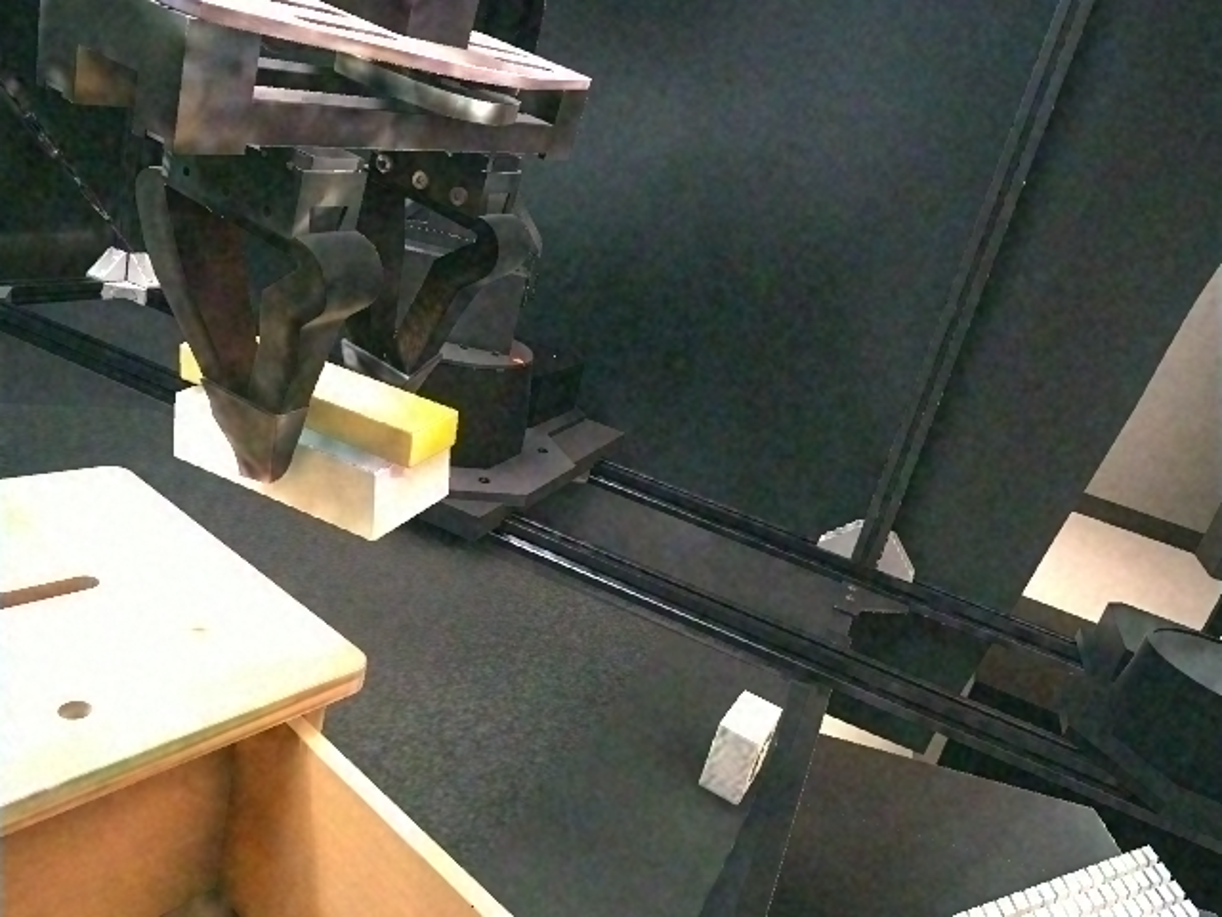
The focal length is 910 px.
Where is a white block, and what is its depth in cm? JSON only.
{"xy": [732, 774], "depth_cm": 42.1}
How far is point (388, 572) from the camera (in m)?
0.541
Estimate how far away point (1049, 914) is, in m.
0.760
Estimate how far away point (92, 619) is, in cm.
25.4
